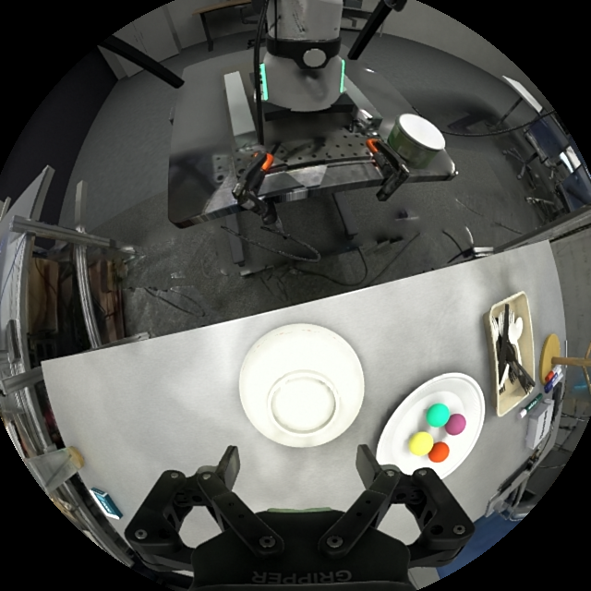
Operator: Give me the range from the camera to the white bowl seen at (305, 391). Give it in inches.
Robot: I'd estimate 8.6 in.
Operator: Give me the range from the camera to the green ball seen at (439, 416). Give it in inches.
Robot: I'd estimate 9.5 in.
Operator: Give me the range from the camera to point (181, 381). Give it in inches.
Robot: I'd estimate 11.3 in.
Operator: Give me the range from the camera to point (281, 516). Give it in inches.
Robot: I'd estimate 2.4 in.
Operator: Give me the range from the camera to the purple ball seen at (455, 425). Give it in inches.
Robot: I'd estimate 9.5 in.
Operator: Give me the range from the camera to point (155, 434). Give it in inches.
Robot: I'd estimate 10.8 in.
